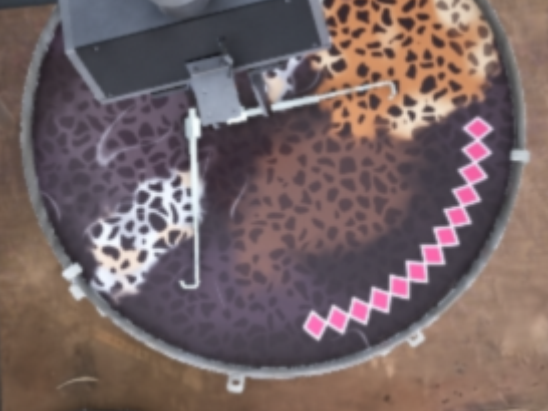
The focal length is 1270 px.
**How far off is the spot at (x=165, y=183) from whoever took this picture?**
That's 104.8 centimetres.

**Would you say the spot at (x=35, y=251) is behind the spot at (x=181, y=153), depth-wise, from the camera's view?**
yes

**How far do you reckon the spot at (x=35, y=251) is from the spot at (x=181, y=153)?**
48.8 centimetres

**Estimate the distance between the camera and the spot at (x=255, y=367).**
The spot at (x=255, y=367) sits about 102.5 centimetres away.

**Where along the depth axis is the spot at (x=302, y=3), counting from the camera?**
78.4 centimetres from the camera.

**Estimate how far from the lens the spot at (x=390, y=165) is.**
Roughly 105.6 centimetres.

**distance from camera to the spot at (x=372, y=121)?**
Maybe 106.1 centimetres.

